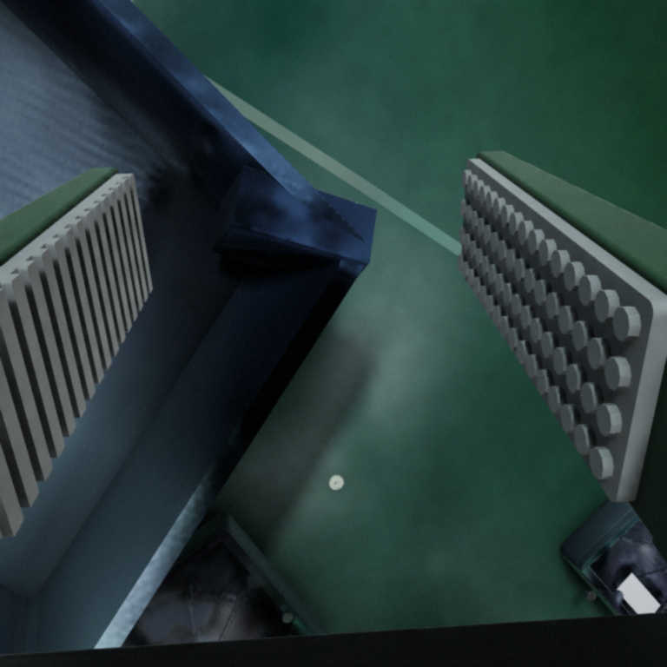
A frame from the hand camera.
which farther the spot at pixel 373,117 or the spot at pixel 618,430 ... spot at pixel 373,117
which nearer the spot at pixel 593,567 or the spot at pixel 527,177 ... spot at pixel 527,177
farther target (the spot at pixel 166,217, the spot at pixel 496,78) ... spot at pixel 496,78
camera depth of the spot at pixel 650,143 (cm) ... 32.6
real distance the spot at pixel 373,117 to the spot at pixel 593,567 (cm) ... 25.1
d(the spot at pixel 650,143, the spot at pixel 496,78) (cm) ... 8.9
distance from the spot at pixel 166,217 to the spot at pixel 527,177 (cm) ... 15.8
